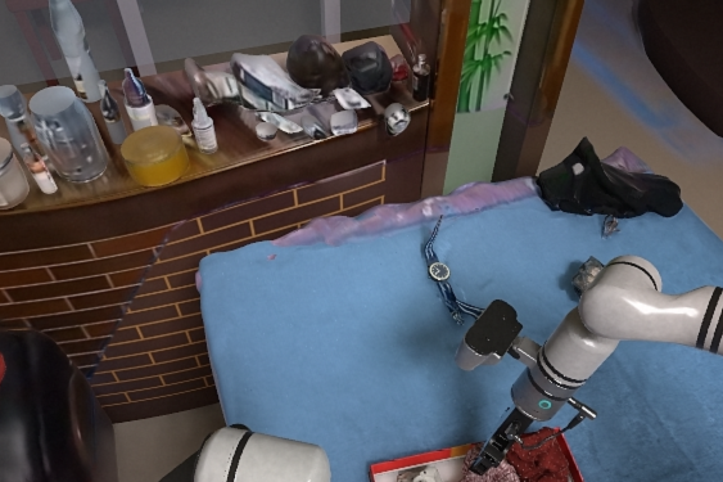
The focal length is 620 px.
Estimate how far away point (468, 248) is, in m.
1.12
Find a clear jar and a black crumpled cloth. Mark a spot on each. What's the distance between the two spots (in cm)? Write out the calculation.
Clear jar: at (89, 160), depth ≈ 106.1 cm
Black crumpled cloth: at (561, 184), depth ≈ 115.4 cm
Difference in the image plane ≈ 83.8 cm
Depth difference = 115.4 - 106.1 = 9.3 cm
Total distance = sqrt(difference in the image plane^2 + depth difference^2) = sqrt(83.8^2 + 9.3^2) = 84.3 cm
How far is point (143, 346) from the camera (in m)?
1.47
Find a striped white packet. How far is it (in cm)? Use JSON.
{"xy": [261, 85], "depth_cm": 118.0}
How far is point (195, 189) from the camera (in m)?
1.15
